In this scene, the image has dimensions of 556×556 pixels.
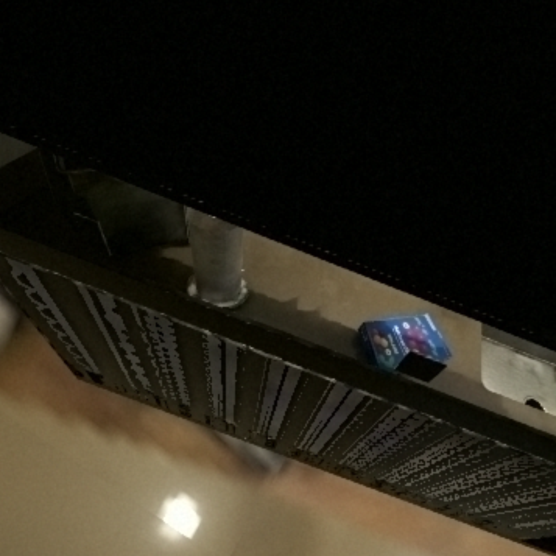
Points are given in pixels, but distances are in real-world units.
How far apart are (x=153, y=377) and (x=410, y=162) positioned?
4.480ft

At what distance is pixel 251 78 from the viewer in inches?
19.48

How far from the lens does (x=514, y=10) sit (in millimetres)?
326

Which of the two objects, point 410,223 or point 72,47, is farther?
point 72,47

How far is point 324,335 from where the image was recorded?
1044 millimetres

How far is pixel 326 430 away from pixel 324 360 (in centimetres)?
54.7

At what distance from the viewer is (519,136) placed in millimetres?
390

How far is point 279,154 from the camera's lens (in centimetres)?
55.5

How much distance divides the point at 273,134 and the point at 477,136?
0.29 metres

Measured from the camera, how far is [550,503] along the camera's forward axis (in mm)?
1061

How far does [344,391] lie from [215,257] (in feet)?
1.80

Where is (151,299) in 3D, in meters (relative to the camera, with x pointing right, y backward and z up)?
(-0.326, -1.018, -0.067)

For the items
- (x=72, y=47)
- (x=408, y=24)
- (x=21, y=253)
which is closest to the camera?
(x=408, y=24)

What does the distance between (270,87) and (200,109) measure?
0.12m

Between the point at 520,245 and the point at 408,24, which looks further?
the point at 520,245

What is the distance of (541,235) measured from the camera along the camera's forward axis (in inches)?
17.88

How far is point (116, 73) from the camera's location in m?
0.58

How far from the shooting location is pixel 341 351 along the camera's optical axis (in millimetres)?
1013

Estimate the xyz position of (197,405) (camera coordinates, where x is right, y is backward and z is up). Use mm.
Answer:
(-336, -1584, -579)

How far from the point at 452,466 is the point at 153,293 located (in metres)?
1.16

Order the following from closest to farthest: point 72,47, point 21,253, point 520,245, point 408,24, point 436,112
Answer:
point 408,24, point 436,112, point 520,245, point 72,47, point 21,253

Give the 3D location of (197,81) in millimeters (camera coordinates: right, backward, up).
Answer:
(-103, -533, 272)

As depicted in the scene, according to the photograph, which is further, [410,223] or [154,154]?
[154,154]
